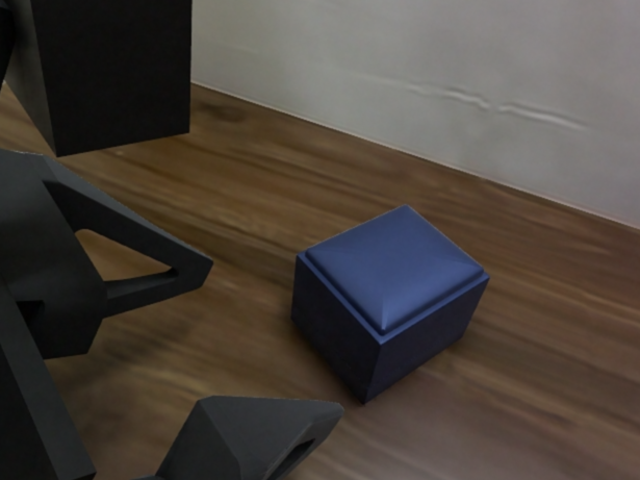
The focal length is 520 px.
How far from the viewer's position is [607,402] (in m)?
0.245

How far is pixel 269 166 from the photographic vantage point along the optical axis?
35.6cm

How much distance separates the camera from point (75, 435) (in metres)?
0.092

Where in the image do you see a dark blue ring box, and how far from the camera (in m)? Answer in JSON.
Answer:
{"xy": [391, 323], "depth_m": 0.202}

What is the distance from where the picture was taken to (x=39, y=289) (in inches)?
4.62

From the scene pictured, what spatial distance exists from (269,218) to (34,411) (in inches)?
9.09

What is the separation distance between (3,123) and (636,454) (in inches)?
16.37

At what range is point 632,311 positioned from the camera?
0.290m

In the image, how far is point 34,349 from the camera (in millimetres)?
103

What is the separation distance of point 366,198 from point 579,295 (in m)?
0.140

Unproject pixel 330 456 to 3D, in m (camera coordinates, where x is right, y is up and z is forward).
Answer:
(0.004, -0.089, 0.216)

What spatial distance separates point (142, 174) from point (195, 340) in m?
0.135

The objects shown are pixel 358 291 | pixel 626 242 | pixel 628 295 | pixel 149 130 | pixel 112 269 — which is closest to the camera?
pixel 149 130

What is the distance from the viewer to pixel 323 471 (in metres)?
0.211

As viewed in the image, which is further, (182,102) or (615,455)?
(615,455)

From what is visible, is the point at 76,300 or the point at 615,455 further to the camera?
the point at 615,455

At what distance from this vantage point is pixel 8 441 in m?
0.096

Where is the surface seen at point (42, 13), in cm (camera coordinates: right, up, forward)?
(-3.6, 2.9, 6.9)
